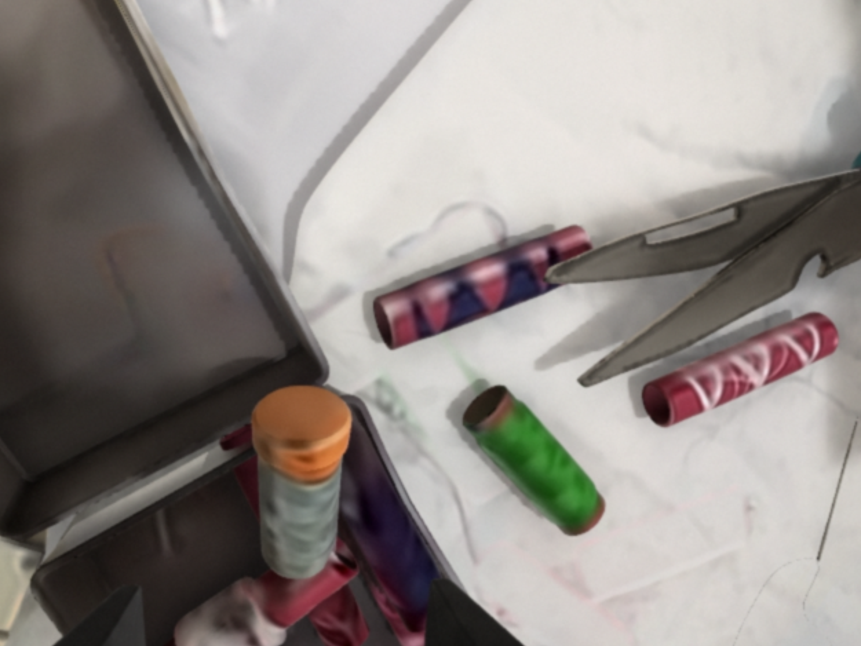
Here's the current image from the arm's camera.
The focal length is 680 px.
> how far do I still have to push forward to be even with the surface at (250, 254)
Answer in m.
0.077 meters.
> Is the TCP nearer the blue handled scissors at pixel (769, 226) or the red navy thread spool at pixel (485, 298)?
The red navy thread spool.
> right shift needed to reach the green thread spool at pixel (537, 460)?
Yes.
> Report the distance the green thread spool at pixel (537, 460) lies ahead of the fingertips along the gripper's heading. Answer in m.
0.069 meters.
> Does the end effector need a leftward or rightward shift to align with the surface at (613, 124)?
Right.
